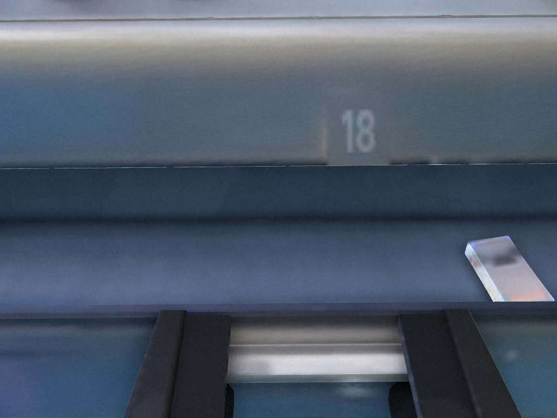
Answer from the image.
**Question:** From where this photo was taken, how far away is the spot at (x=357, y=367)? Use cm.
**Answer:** ~12.0 cm.

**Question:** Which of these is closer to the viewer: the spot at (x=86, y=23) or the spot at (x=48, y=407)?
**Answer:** The spot at (x=86, y=23).

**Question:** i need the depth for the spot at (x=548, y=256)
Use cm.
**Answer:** ~17.4 cm.

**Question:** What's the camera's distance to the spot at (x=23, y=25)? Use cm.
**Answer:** ~11.2 cm.

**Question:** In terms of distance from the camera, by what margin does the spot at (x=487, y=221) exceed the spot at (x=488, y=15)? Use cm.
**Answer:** ~7.1 cm.

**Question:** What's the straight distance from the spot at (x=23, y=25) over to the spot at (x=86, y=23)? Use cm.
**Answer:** ~1.0 cm.

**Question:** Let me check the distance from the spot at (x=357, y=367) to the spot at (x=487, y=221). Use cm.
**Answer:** ~8.1 cm.

